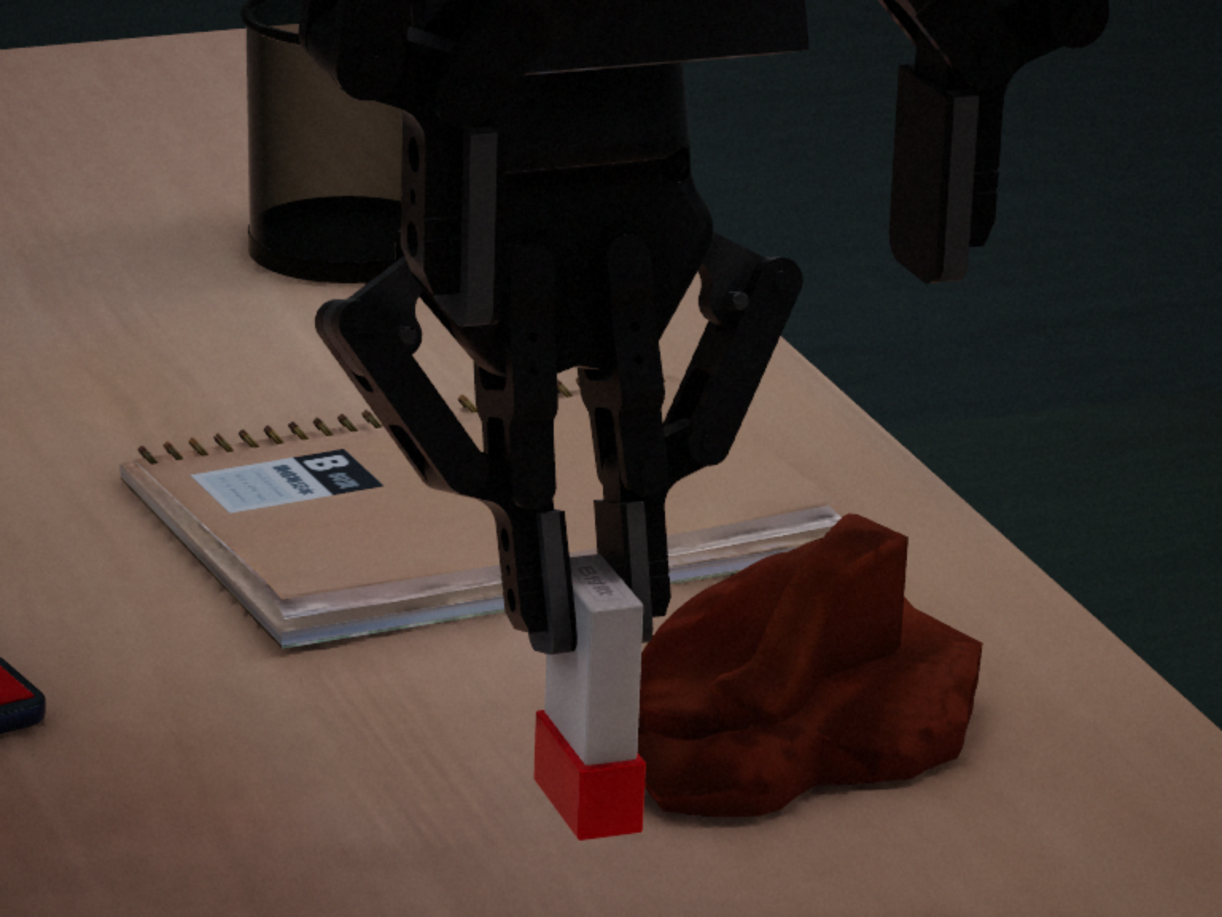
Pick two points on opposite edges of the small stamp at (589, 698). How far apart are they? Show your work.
Physical size ~ 7.5 cm
Opposite edges: (589, 556), (589, 838)
Size in pixels = 838 - 556 = 282 px
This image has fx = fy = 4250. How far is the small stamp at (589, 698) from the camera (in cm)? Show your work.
Depth = focal length * physical size / size in pixels = 4250 * 7.5 / 282 = 113.0 cm
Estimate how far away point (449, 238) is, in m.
0.762
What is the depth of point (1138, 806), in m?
1.267
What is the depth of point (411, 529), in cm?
142.2
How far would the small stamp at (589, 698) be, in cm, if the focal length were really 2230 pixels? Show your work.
Depth = focal length * physical size / size in pixels = 2230 * 7.5 / 282 = 59.3 cm
